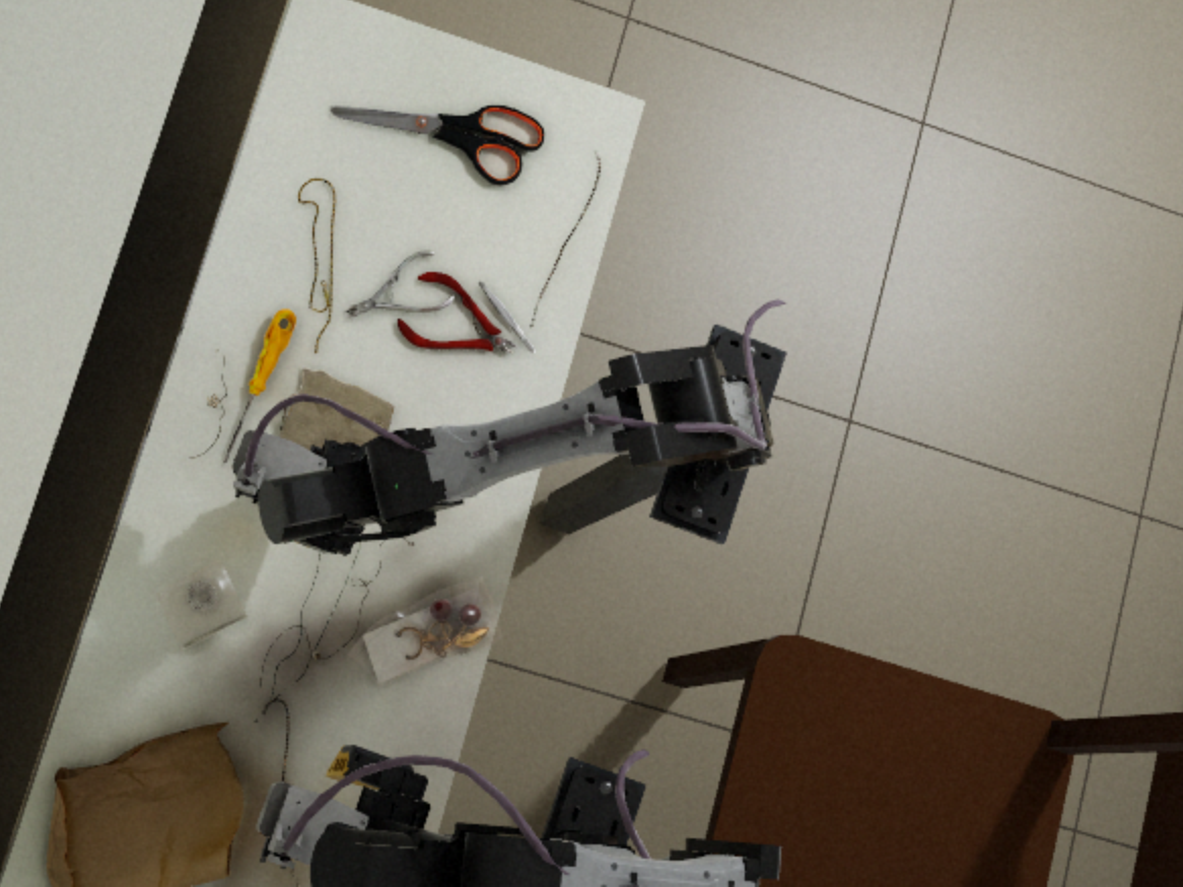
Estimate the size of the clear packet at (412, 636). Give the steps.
True size ≈ 14.5 cm
Edge pixels: (353, 659), (494, 606)
Size in pixels = √((494 - 353)² + (659 - 606)²) = 151 px
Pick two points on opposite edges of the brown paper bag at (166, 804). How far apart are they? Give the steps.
True size ≈ 16.9 cm
Edge pixels: (53, 804), (243, 804)
Size in pixels = 243 - 53 = 190 px
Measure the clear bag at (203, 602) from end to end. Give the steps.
True size ≈ 6.6 cm
Edge pixels: (168, 621), (232, 588)
Size in pixels = √((232 - 168)² + (621 - 588)²) = 72 px
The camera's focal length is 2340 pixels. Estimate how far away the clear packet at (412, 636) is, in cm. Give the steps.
Depth = focal length · true size / size in pixels = 2340 · 14.5 / 151 = 224.7 cm
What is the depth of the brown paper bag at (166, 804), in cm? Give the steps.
Depth = focal length · true size / size in pixels = 2340 · 16.9 / 190 = 208.1 cm
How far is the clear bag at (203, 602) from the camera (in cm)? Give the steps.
Depth = focal length · true size / size in pixels = 2340 · 6.6 / 72 = 214.5 cm
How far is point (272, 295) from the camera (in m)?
2.29
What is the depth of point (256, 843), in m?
2.18
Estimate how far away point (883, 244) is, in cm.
328.6
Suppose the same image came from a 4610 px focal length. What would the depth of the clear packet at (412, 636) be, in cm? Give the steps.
Depth = focal length · true size / size in pixels = 4610 · 14.5 / 151 = 442.7 cm
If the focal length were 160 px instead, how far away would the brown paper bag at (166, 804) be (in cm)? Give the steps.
Depth = focal length · true size / size in pixels = 160 · 16.9 / 190 = 14.2 cm
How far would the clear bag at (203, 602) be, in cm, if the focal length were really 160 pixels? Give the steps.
Depth = focal length · true size / size in pixels = 160 · 6.6 / 72 = 14.7 cm
